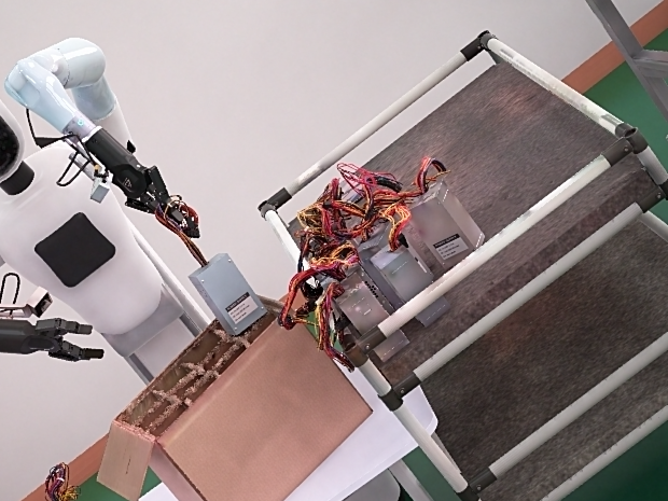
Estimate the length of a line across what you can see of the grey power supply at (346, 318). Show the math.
Real size ~ 14.1 cm
Opposite edges: (326, 349), (367, 287)
Size in pixels = sqrt((367 - 326)**2 + (349 - 287)**2) = 74 px
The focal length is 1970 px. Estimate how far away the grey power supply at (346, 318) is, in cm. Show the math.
Distance = focal length * real size / size in pixels = 1970 * 14.1 / 74 = 375.4 cm
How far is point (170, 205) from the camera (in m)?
4.035
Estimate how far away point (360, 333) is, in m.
3.836
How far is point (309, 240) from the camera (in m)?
3.937
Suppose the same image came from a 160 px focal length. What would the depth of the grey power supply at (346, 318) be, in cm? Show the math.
Distance = focal length * real size / size in pixels = 160 * 14.1 / 74 = 30.5 cm
